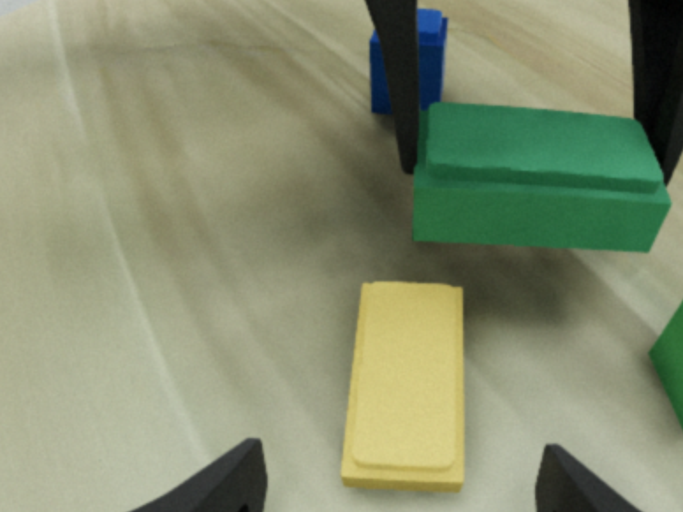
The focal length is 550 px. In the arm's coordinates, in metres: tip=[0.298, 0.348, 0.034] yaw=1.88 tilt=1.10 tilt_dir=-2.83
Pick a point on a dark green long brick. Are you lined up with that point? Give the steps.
Dark green long brick: at (500, 182)
Going straight down, the gripper lands at: (399, 506)
Error right in the image ≈ 0.021 m
Error up in the image ≈ 0.058 m
Image right, in the arm's axes = (cos(yaw), sin(yaw)) = (cos(1.88), sin(1.88)) = (-0.304, 0.953)
Image up, in the arm's axes = (-sin(yaw), cos(yaw)) = (-0.953, -0.304)
Move = error right × image right + error up × image up = 0.021 × (-0.304, 0.953) + 0.058 × (-0.953, -0.304) = (-0.062, 0.002) m
Goal = tip + move = (0.298, 0.348) + (-0.062, 0.002) = (0.236, 0.350) m
Distance to move = √((-0.062)² + 0.002²) = 0.062 m
Lined up (within 0.02 m)? 0.062 ≥ 0.02, so no
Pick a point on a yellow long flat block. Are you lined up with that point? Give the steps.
Yellow long flat block: at (423, 421)
Going straight down, the gripper lands at: (399, 506)
Error right in the image ≈ 0.005 m
Error up in the image ≈ 0.020 m
Image right, in the arm's axes = (cos(yaw), sin(yaw)) = (cos(1.88), sin(1.88)) = (-0.304, 0.953)
Image up, in the arm's axes = (-sin(yaw), cos(yaw)) = (-0.953, -0.304)
Move = error right × image right + error up × image up = 0.005 × (-0.304, 0.953) + 0.020 × (-0.953, -0.304) = (-0.021, -0.001) m
Goal = tip + move = (0.298, 0.348) + (-0.021, -0.001) = (0.277, 0.347) m
Distance to move = √((-0.021)² + (-0.001)²) = 0.021 m
Lined up (within 0.02 m)? 0.021 ≥ 0.02, so no
